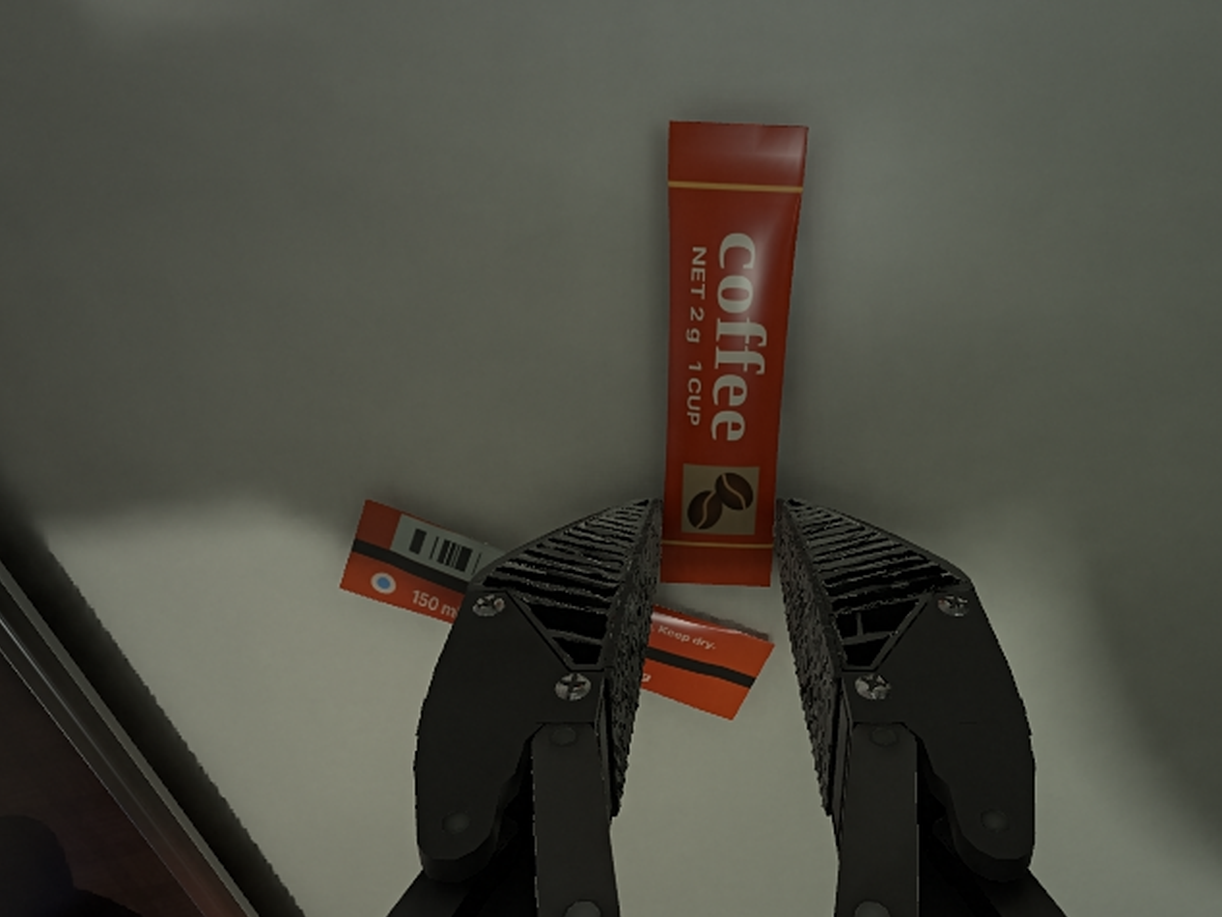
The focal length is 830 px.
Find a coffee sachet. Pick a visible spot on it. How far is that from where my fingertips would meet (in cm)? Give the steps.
Where the fingertips would meet: pixel (718, 516), depth ~ 18.4 cm
Coffee sachet: pixel (738, 304), depth ~ 16.0 cm
Ahead = object depth - fingertip depth = 16.0 - 18.4 = -2.4 cm
Right of the fingertips ~ 0.4 cm
Down from the fingertips ~ -4.3 cm
Distance = sqrt(ahead**2 + right**2 + down**2) = sqrt((-2.4)**2 + 0.4**2 + (-4.3)**2) = 4.9 cm
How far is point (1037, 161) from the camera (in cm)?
15.6
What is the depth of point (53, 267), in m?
0.163
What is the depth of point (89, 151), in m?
0.154
